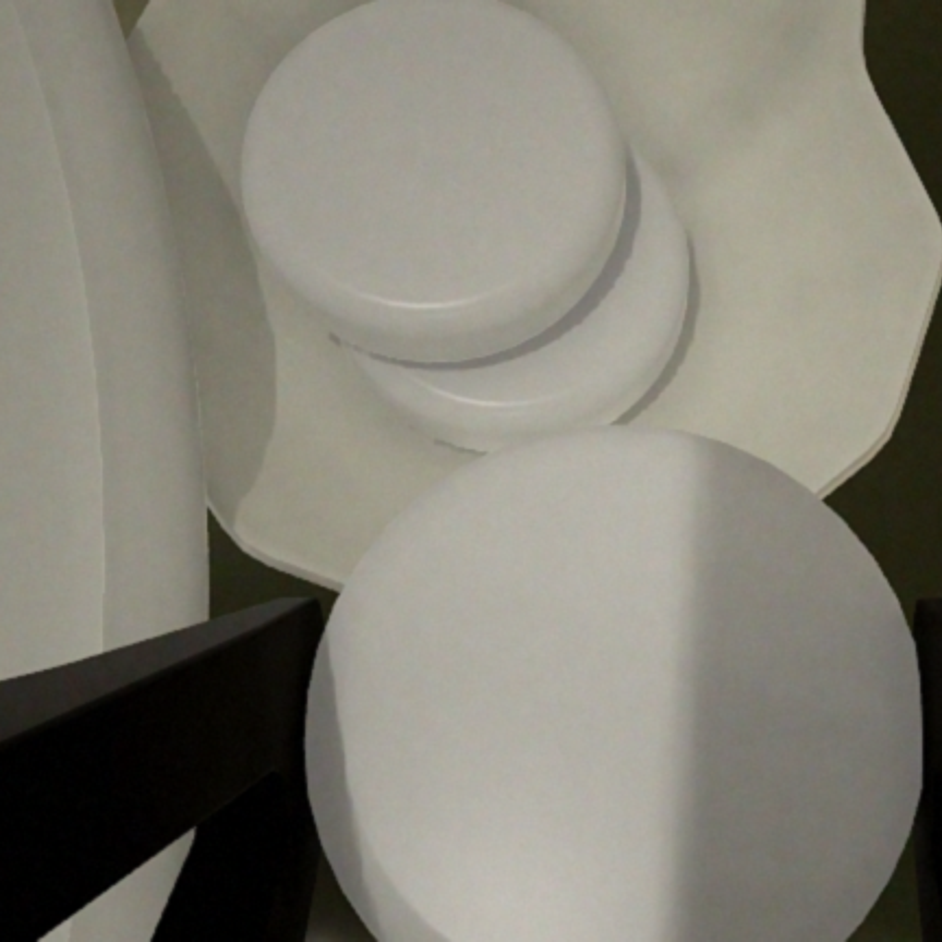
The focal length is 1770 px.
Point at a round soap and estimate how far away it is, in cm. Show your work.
Position in the image: (513, 679)
Endpoints: (310, 683), (920, 683)
Size in pixels = 920 - 310 = 610 px
Real size ~ 4.2 cm
Distance from the camera = focal length * real size / size in pixels = 1770 * 4.2 / 610 = 12.2 cm
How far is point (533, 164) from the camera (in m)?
0.200
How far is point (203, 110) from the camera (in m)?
0.211
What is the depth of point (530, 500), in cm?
12.6
